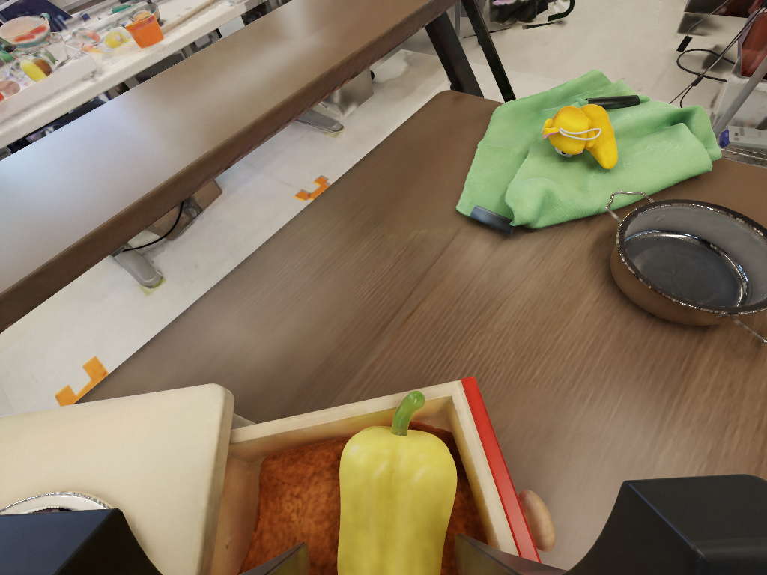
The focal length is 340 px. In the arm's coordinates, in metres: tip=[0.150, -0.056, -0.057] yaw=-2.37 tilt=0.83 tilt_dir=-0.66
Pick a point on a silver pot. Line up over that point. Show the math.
Silver pot: pixel (675, 254)
Where the gripper would land: (388, 544)
Offset right in the image ≈ 0.230 m
Offset up in the image ≈ 0.169 m
Image right, in the arm's axes = (cos(yaw), sin(yaw)) = (cos(-2.37), sin(-2.37)) = (-0.717, -0.697)
Image up, in the arm's axes = (-sin(yaw), cos(yaw)) = (0.697, -0.717)
Move = offset right × image right + offset up × image up = 0.230 × (-0.717, -0.697) + 0.169 × (0.697, -0.717) = (-0.047, -0.281) m
Goal = tip + move = (0.150, -0.056) + (-0.047, -0.281) = (0.103, -0.337) m
Distance to move = √((-0.047)² + (-0.281)²) = 0.285 m
Lined up before the move (within 0.02 m)? 0.285 ≥ 0.02, so no
